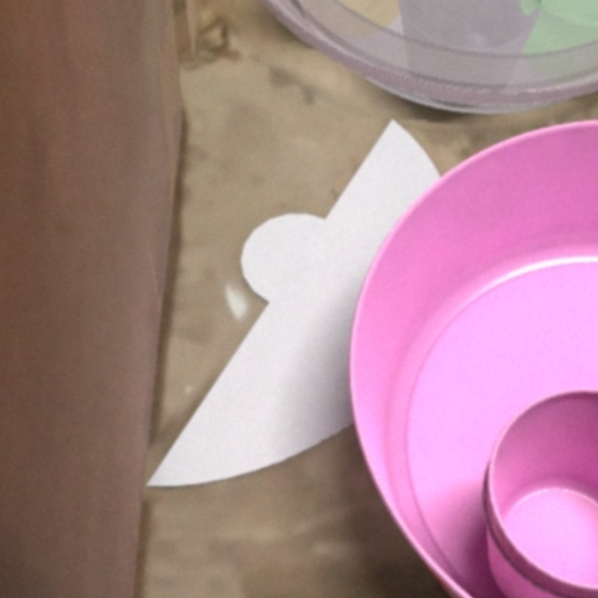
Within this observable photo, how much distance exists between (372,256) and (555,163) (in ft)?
0.327

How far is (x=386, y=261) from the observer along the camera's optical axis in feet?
1.647

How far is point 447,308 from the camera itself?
56.8cm

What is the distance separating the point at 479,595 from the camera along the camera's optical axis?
498mm

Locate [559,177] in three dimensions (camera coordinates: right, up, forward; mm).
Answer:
(120, 56, 549)

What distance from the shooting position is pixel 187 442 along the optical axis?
0.536 metres

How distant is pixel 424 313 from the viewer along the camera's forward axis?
55.8 cm

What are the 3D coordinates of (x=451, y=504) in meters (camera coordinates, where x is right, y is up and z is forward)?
(0.066, -0.089, 0.518)

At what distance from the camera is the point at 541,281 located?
574mm

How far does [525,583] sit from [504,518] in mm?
58

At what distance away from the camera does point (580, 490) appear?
50.0 cm

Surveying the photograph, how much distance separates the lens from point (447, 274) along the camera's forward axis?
1.829ft

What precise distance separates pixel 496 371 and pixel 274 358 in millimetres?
102

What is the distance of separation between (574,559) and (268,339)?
0.566ft

